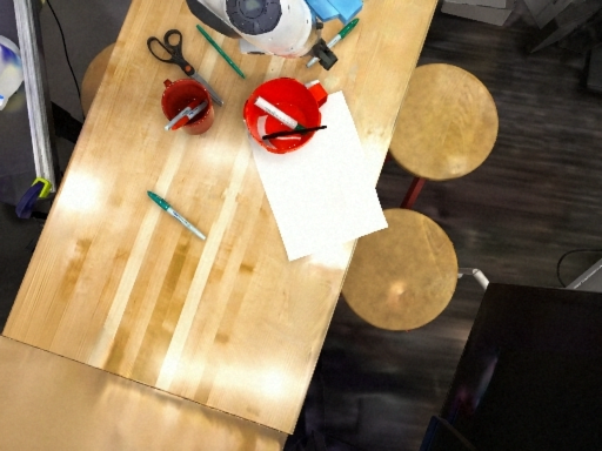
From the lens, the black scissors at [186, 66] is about 35.6 inches away.
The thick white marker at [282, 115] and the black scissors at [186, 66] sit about 8.8 inches from each other.
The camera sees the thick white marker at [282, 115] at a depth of 34.3 inches.
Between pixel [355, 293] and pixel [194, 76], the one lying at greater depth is pixel [355, 293].
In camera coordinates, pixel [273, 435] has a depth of 34.4 inches.
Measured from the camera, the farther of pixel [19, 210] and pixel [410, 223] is pixel [410, 223].
